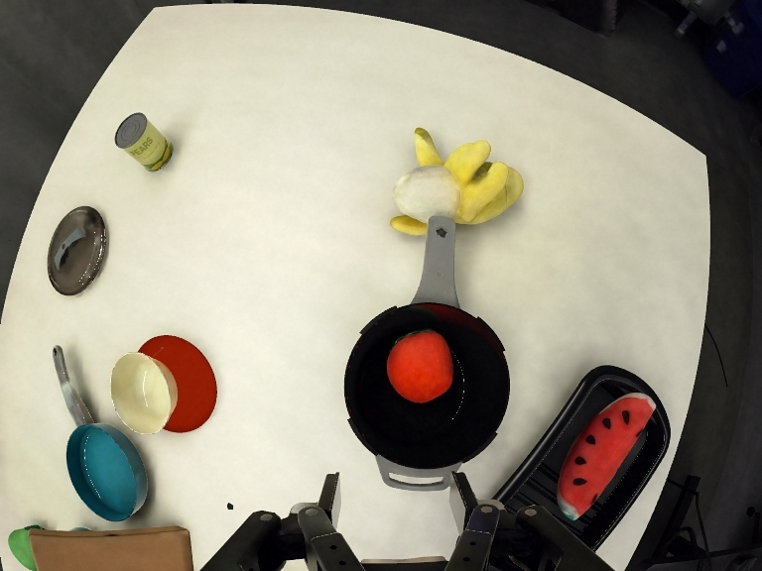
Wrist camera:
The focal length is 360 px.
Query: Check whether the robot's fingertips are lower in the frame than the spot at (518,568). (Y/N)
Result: N.
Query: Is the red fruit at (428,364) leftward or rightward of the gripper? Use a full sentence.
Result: In the photo, the red fruit at (428,364) is found to the right of the gripper.
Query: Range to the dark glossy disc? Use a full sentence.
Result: The estimated depth of the dark glossy disc from the camera is 316 mm.
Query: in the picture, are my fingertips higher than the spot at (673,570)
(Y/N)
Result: Y.
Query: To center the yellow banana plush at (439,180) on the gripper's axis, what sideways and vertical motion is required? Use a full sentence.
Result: Move the gripper 38 mm to the right and 194 mm up.
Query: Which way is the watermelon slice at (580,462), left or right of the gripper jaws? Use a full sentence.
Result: Relative to my fingers, the watermelon slice at (580,462) is on my right.
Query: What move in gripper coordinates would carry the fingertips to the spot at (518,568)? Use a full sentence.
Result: The gripper should go 137 mm to the right, 188 mm down and 106 mm forward.
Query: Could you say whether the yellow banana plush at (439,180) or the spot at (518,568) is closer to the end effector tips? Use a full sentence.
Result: Of the yellow banana plush at (439,180) and the spot at (518,568), the manipulator's fingertips sit nearer to the yellow banana plush at (439,180).
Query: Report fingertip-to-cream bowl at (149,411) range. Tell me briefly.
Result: The cream bowl sits 271 mm from the gripper's fingertips.
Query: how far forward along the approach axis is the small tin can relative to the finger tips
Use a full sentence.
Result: Looking down the gripper's axis, the fingertips are behind the small tin can by 141 mm.
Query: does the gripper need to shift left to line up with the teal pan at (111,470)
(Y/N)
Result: Y.
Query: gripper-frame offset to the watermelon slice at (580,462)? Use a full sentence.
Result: Move 172 mm to the right, 49 mm down and 88 mm forward.
